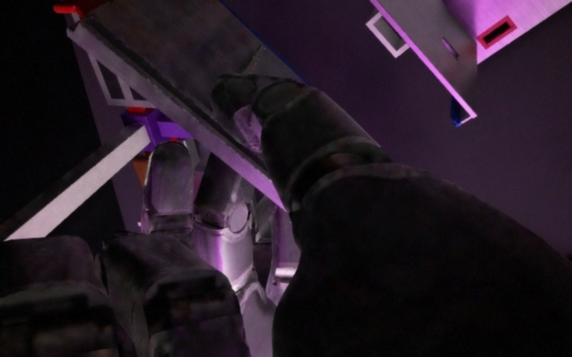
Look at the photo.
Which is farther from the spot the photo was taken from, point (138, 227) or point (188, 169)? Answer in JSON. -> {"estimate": "point (138, 227)"}
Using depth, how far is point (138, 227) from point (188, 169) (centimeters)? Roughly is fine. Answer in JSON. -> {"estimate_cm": 42}
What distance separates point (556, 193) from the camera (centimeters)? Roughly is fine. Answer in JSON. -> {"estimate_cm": 31}
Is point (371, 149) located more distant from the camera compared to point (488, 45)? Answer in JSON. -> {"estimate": false}
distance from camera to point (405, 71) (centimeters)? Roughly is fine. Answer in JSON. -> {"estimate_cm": 30}
